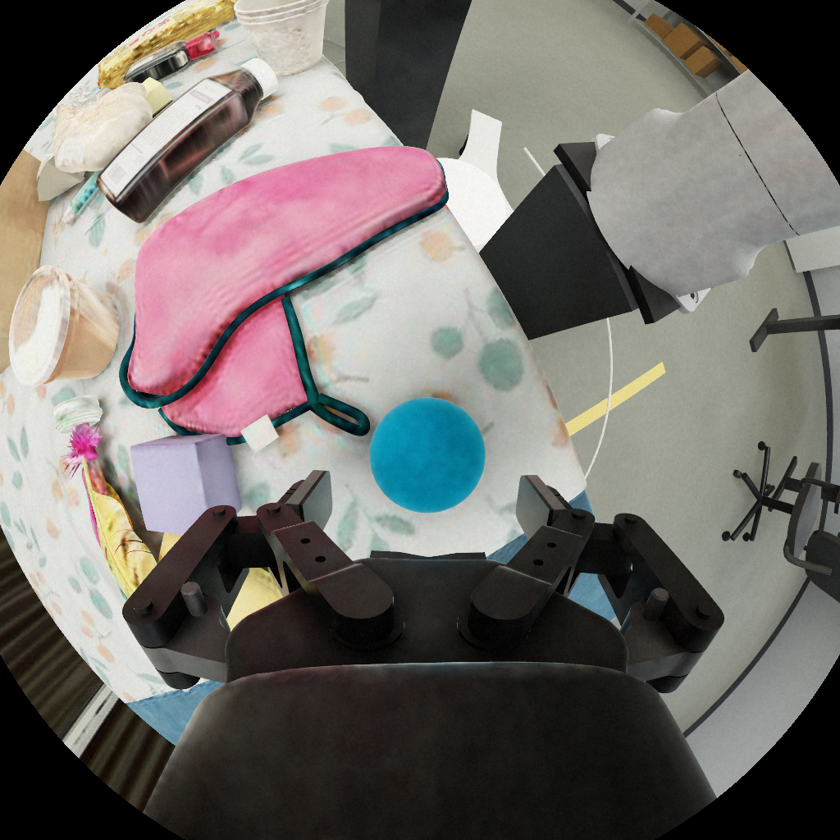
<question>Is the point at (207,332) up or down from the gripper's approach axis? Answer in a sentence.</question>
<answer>In the gripper frame, pointing straight at the point at (207,332) requires the gripper to move up.</answer>
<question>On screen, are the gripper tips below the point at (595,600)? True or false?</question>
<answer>False.</answer>
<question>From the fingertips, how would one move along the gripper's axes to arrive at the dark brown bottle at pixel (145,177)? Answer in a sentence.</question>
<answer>Along the gripper's own axes, the dark brown bottle at pixel (145,177) is offset from the fingertips by 18.7 centimetres to the left, 19.6 centimetres up and 1.5 centimetres forward.</answer>
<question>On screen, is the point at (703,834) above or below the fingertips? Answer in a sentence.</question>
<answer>In the camera image, the point at (703,834) is below the fingertips.</answer>
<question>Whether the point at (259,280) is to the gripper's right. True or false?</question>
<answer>false</answer>
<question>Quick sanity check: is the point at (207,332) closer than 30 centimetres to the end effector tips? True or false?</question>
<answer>true</answer>
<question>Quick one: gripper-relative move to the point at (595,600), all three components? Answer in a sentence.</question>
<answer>To bring the fingertips to the point at (595,600), the gripper must move 15.9 centimetres to the right, 15.1 centimetres down and 6.2 centimetres forward.</answer>
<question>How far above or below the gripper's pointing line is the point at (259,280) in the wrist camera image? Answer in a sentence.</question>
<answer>From the hand camera's perspective, the point at (259,280) is offset from the gripper centerline by 10.5 centimetres up.</answer>
